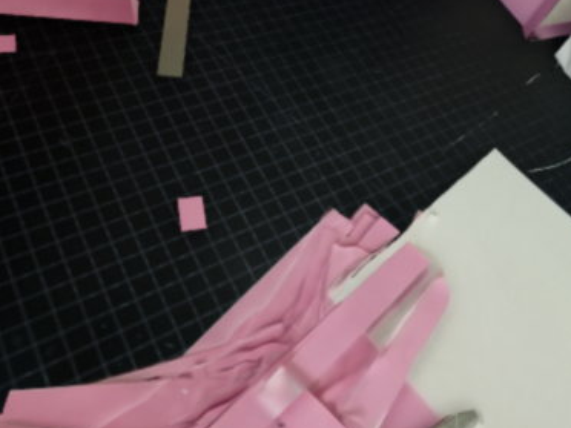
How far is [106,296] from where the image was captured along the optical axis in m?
0.216

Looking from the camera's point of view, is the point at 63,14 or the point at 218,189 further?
the point at 63,14

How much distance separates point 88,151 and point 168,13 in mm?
105

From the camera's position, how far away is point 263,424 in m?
0.185

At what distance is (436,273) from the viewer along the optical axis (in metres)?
0.227

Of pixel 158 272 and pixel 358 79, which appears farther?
pixel 358 79

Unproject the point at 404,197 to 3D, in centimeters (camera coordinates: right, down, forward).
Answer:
(6.9, -1.0, 26.0)

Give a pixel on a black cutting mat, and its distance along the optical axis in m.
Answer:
[95, 160], 0.244 m

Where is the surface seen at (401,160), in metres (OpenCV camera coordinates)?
(0.070, -0.032, 0.272)

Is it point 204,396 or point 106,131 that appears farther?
point 106,131

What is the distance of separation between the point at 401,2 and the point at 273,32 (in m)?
0.109

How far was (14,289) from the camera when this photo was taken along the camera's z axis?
0.698ft

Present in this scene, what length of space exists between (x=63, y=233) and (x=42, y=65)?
0.101 m

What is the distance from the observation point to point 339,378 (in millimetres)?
204

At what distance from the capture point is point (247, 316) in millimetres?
218

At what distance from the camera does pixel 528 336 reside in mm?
224

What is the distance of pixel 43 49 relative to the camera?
0.885 feet

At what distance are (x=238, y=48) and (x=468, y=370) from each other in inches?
8.84

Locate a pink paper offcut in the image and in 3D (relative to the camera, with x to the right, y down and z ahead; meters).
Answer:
[292,370], at (0.004, 0.064, 0.195)
